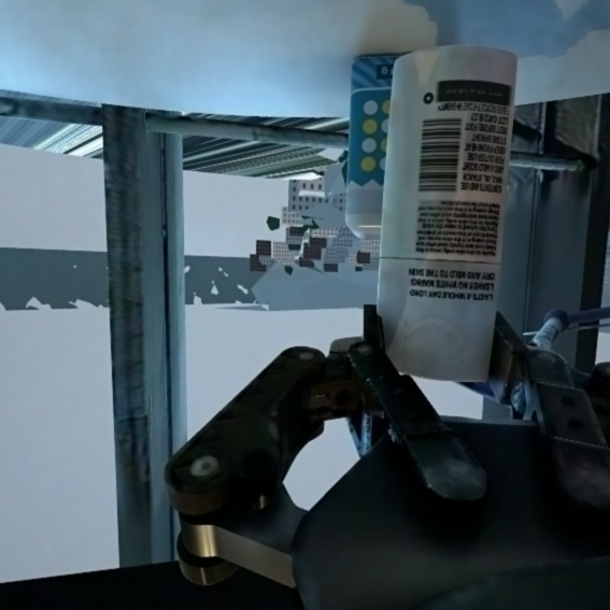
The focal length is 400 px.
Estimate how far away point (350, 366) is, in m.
0.12
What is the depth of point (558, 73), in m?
0.23
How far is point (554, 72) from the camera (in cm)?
22.6
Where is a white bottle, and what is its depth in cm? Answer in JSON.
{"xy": [448, 162], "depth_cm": 14.0}
